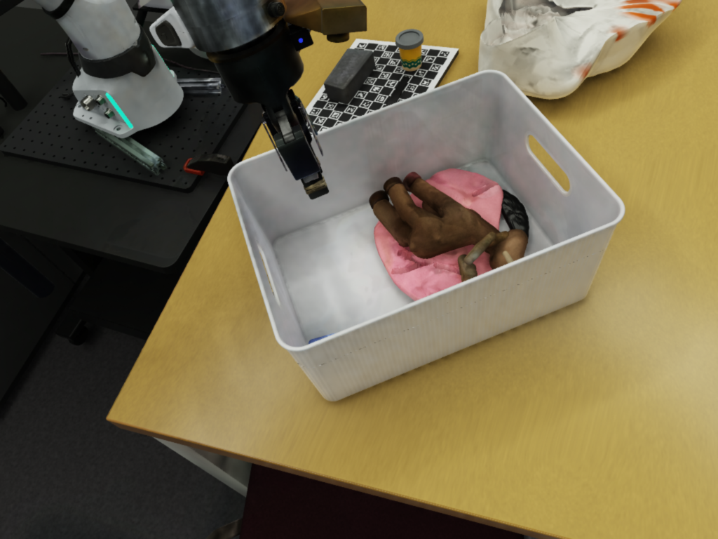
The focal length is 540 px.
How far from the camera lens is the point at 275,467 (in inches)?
25.26

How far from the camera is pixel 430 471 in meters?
0.589

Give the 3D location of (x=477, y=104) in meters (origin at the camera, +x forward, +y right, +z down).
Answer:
(0.743, 0.163, -0.227)

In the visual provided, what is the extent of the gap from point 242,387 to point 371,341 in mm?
216

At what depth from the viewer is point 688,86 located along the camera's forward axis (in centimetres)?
85.1

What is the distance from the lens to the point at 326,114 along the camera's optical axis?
0.941m

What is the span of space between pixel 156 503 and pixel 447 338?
1.388 metres

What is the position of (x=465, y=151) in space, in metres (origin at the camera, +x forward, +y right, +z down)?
(0.804, 0.160, -0.176)

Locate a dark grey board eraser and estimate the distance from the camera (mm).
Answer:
(350, 81), 929 mm

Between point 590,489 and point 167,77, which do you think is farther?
point 167,77

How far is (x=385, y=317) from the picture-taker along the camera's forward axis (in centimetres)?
52.6

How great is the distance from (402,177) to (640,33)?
16.98 inches

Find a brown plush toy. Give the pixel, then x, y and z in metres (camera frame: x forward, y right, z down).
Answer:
(434, 229), at (0.686, 0.096, -0.050)

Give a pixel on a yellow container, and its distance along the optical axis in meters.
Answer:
(412, 44), 0.919 meters

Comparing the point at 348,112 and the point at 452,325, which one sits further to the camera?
the point at 348,112

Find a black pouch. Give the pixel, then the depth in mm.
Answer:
[515, 207], 753 mm

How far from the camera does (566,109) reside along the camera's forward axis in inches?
34.11

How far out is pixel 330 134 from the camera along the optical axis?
27.42 inches

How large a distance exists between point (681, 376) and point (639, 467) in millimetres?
119

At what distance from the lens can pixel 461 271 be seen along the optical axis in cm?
69.7

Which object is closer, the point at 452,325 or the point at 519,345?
the point at 452,325
